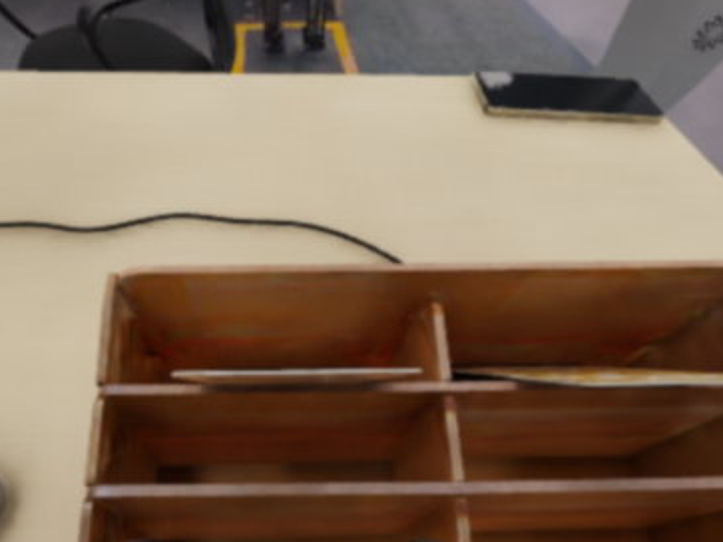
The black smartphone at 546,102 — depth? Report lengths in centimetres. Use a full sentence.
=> The distance from the camera to the black smartphone at 546,102 is 45.0 cm.
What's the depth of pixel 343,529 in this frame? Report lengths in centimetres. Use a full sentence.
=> Pixel 343,529 appears at a camera distance of 16.9 cm.
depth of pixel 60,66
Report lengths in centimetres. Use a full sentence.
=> The range from the camera to pixel 60,66 is 86.3 cm.
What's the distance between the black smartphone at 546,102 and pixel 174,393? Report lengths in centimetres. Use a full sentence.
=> Going straight from the black smartphone at 546,102 to pixel 174,393 covers 44.2 cm.
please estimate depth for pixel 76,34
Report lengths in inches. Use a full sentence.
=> Pixel 76,34 has a depth from the camera of 37.5 in.
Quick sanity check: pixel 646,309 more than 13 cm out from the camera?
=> Yes
